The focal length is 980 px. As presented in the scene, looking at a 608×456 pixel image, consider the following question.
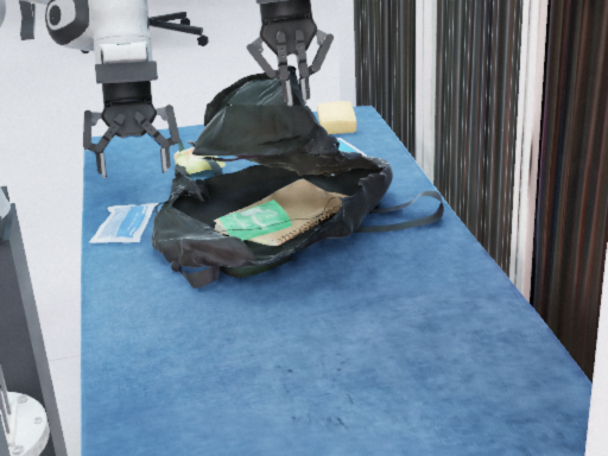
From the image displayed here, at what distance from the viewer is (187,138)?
6.248 feet

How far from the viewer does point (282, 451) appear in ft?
3.527

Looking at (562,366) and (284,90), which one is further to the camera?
(284,90)

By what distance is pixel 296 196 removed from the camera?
1608mm

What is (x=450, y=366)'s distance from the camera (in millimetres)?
1199

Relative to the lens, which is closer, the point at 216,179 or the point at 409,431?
the point at 409,431

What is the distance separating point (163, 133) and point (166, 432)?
3.046 feet

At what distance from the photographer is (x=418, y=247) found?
146.9 centimetres

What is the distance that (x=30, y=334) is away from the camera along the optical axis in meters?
1.655

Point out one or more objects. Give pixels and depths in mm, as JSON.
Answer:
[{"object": "yellow sponge", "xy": [329, 113], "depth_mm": 1903}, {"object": "black backpack", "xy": [259, 115], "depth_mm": 1491}]

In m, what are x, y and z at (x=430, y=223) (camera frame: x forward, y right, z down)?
(1.535, 0.199, -0.007)

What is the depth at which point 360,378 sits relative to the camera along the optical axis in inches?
46.74

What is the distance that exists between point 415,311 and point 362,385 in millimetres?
176

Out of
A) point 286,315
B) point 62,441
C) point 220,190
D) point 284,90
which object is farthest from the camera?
point 62,441

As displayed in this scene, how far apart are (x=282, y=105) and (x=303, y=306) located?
32.5 centimetres

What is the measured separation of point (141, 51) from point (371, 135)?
0.571 meters

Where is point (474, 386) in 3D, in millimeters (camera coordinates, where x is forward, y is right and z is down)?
(1161, 202, 188)

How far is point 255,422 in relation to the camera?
1.123m
